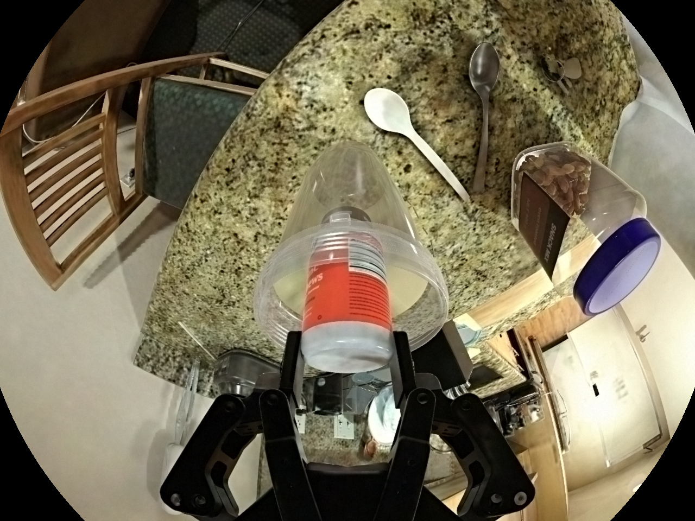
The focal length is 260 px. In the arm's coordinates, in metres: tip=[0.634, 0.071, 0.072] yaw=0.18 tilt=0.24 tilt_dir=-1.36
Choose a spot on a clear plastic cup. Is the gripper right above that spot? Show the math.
Clear plastic cup: at (322, 216)
Spot straight below the gripper: (346, 237)
Error right in the picture ≈ -0.012 m
Error up in the picture ≈ 0.059 m
Picture right, in the arm's axes = (cos(yaw), sin(yaw)) = (cos(0.18), sin(0.18)) = (0.984, 0.179)
Picture up, in the arm's axes = (-sin(yaw), cos(yaw)) = (-0.179, 0.984)
Move = error right × picture right + error up × picture up = -0.012 × (0.984, 0.179) + 0.059 × (-0.179, 0.984) = (-0.022, 0.056) m
Goal = tip + move = (0.634, 0.071) + (-0.022, 0.056) = (0.612, 0.127) m
Distance to move = √((-0.022)² + 0.056²) = 0.060 m
Lined up (within 0.02 m)? 0.060 ≥ 0.02, so no
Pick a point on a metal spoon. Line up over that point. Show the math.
Metal spoon: at (481, 75)
Spot straight below the gripper: (346, 237)
Error right in the picture ≈ 0.133 m
Error up in the picture ≈ 0.131 m
Picture right, in the arm's axes = (cos(yaw), sin(yaw)) = (cos(0.18), sin(0.18)) = (0.984, 0.179)
Picture up, in the arm's axes = (-sin(yaw), cos(yaw)) = (-0.179, 0.984)
Move = error right × picture right + error up × picture up = 0.133 × (0.984, 0.179) + 0.131 × (-0.179, 0.984) = (0.107, 0.153) m
Goal = tip + move = (0.634, 0.071) + (0.107, 0.153) = (0.741, 0.224) m
Distance to move = √(0.107² + 0.153²) = 0.187 m
Lined up before moving (within 0.02 m)? 0.187 ≥ 0.02, so no
